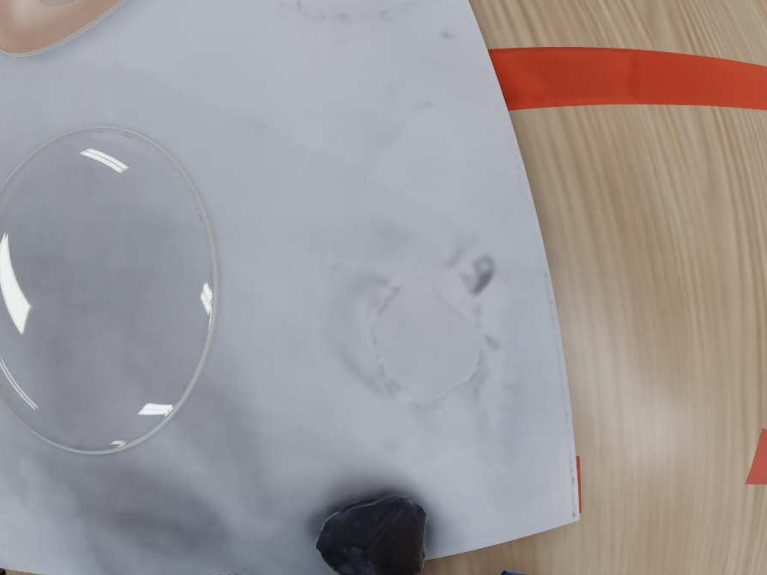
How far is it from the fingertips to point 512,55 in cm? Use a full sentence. Point 512,55 sits 14.1 cm from the gripper's fingertips.
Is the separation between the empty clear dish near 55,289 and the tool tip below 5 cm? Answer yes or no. no
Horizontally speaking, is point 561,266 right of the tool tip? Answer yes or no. yes
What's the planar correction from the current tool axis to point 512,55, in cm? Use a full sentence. The in-plane displacement from the gripper axis to point 512,55 amounts to 4.0 cm right and 12.8 cm up.
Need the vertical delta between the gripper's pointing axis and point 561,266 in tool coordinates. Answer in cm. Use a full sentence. In the end effector frame, the vertical misalignment between the approach axis and point 561,266 is 6.8 cm up.
